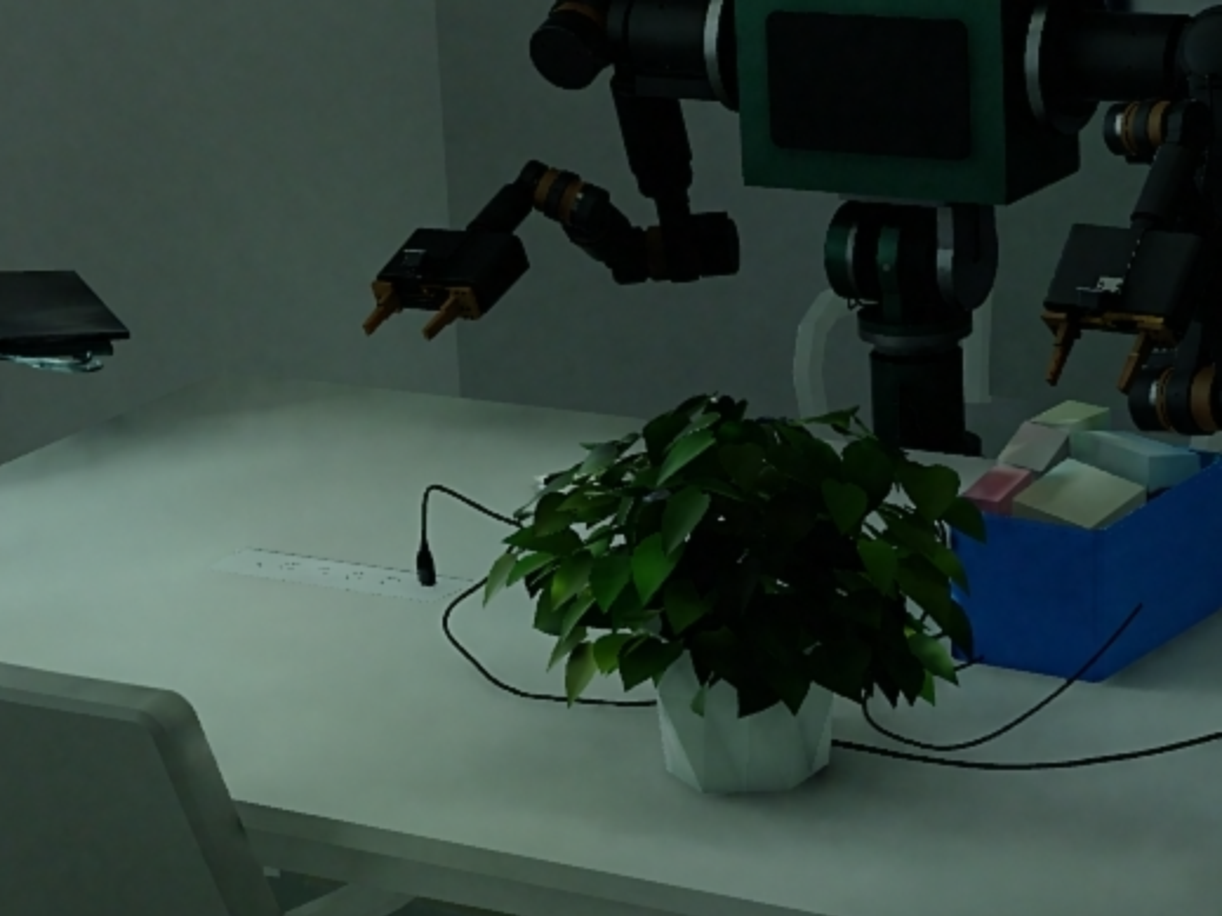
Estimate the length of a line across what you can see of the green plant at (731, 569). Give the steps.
Physical size: about 36.7 cm
Edges: (575, 464), (934, 706)
Apparent size = sqrt((934 - 575)^2 + (706 - 464)^2) = 433 px
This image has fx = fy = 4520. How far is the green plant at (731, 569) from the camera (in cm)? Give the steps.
Distance from the camera = focal length * physical size / apparent size = 4520 * 36.7 / 433 = 383.1 cm
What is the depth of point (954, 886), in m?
3.632
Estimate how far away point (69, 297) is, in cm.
520.8
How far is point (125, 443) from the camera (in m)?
5.050
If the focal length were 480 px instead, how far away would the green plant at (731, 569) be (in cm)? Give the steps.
Distance from the camera = focal length * physical size / apparent size = 480 * 36.7 / 433 = 40.7 cm
